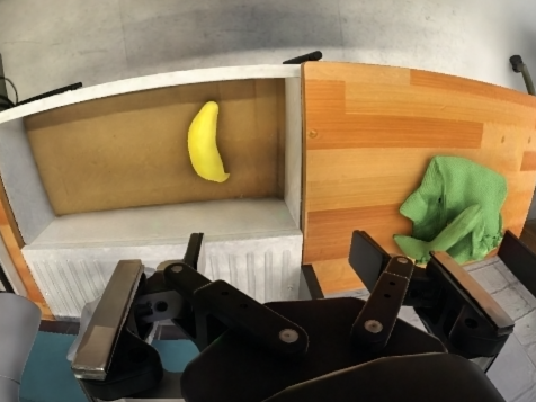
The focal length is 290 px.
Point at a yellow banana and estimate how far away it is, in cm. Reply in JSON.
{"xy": [211, 161], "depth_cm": 31.1}
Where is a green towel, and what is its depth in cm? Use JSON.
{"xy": [443, 203], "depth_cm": 23.7}
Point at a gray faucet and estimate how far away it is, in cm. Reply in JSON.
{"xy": [12, 337], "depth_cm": 12.4}
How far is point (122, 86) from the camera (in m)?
0.223
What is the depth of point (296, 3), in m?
0.634
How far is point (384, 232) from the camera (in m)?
0.277
